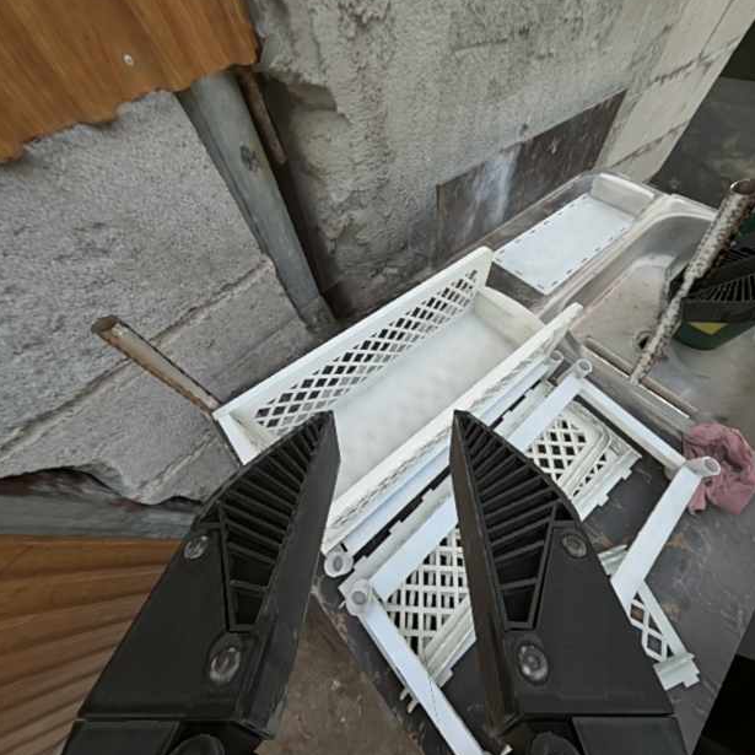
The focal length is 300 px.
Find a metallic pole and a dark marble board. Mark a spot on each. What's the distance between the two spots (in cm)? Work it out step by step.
Metallic pole: at (135, 343), depth ≈ 19.1 cm
Dark marble board: at (464, 219), depth ≈ 55.3 cm
Gap in the image plane ≈ 39.5 cm
Depth gap = 55.3 - 19.1 = 36.2 cm
Total distance = √(gap in the image plane² + depth gap²) = √(39.5² + 36.2²) = 53.6 cm
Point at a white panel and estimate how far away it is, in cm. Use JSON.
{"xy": [540, 267], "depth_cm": 58.9}
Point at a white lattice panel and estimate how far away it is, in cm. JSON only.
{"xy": [435, 653], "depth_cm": 28.2}
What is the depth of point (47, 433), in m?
0.323
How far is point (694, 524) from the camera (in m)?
0.354
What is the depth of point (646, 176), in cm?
122.3
